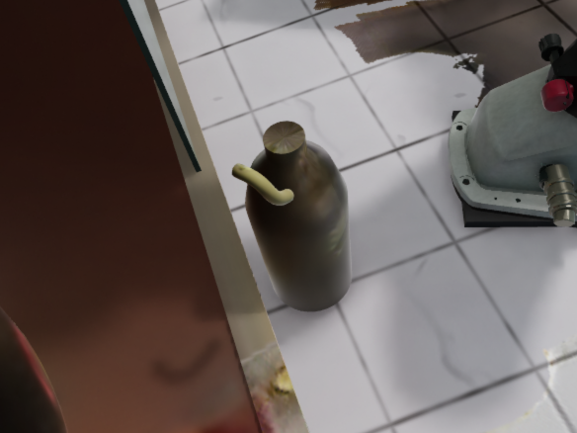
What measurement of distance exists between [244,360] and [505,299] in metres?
0.281

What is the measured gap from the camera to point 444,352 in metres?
0.531

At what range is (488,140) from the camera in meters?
0.567

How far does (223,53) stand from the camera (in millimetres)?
820

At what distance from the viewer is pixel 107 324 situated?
0.505m

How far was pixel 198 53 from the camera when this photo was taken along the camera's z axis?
82.8 centimetres

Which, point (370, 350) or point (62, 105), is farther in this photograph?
point (62, 105)

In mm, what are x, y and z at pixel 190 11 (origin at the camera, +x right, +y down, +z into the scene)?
(-166, -344, 889)

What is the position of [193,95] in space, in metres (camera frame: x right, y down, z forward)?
(-0.141, -0.179, 0.779)

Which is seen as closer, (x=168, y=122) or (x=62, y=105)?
(x=168, y=122)

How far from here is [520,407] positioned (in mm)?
496

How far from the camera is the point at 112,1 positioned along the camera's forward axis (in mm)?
796

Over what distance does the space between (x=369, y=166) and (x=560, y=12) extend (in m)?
0.375

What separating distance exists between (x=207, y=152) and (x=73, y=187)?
16.4 cm

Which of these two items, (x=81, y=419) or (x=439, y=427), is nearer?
(x=81, y=419)

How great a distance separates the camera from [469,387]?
51.1 cm

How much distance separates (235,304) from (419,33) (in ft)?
1.692

